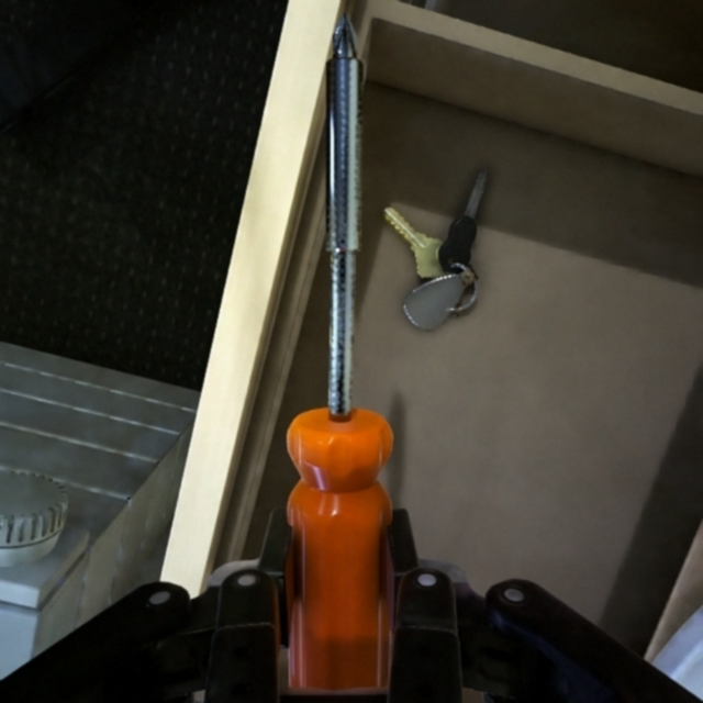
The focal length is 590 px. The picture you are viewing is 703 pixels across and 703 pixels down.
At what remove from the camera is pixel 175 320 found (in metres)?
0.896

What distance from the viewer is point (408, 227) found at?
33.8cm

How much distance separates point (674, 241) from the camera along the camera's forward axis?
34.5 centimetres

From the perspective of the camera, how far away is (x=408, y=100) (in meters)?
0.329

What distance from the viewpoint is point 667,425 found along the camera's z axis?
36.6 centimetres

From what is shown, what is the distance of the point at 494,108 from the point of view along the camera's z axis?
0.314m

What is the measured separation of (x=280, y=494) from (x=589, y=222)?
0.248 meters

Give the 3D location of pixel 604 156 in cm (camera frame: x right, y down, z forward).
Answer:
(14.4, -11.1, 33.5)

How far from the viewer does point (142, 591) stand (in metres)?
0.129

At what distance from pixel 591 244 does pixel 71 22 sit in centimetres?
73.7

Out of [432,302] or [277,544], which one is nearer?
[277,544]

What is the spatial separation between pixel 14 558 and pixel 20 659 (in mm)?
56

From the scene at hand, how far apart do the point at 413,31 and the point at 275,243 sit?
0.338ft

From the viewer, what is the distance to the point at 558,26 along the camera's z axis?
0.475 metres

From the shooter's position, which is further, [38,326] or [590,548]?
[38,326]

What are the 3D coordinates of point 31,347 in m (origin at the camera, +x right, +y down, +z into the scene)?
(-0.490, -0.006, 0.904)

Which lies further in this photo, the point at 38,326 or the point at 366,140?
the point at 38,326
